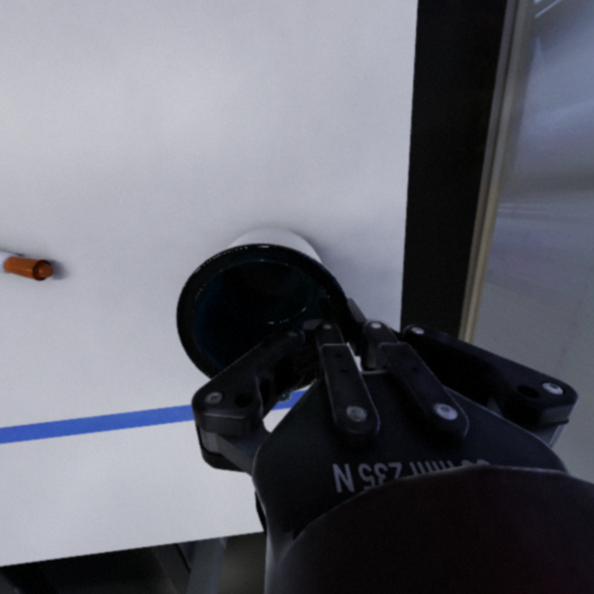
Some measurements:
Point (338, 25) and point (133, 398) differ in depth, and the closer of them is point (338, 25).
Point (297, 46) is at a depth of 17.2 cm.
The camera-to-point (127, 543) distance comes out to 37.1 cm.
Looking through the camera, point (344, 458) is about 6.6 cm away.
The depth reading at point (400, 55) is 17.9 cm.
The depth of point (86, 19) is 15.8 cm.
